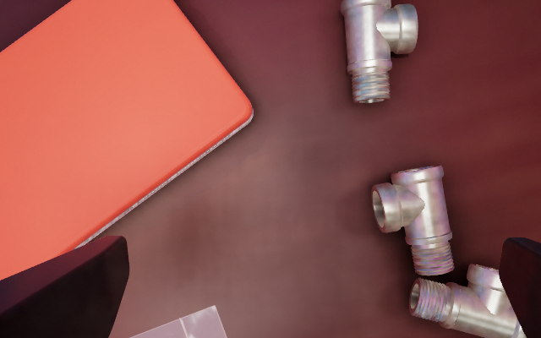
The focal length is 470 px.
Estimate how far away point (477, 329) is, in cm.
23.3
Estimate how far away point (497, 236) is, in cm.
25.6
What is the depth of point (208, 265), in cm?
25.5
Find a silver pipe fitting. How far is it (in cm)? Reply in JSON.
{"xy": [428, 220], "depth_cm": 23.4}
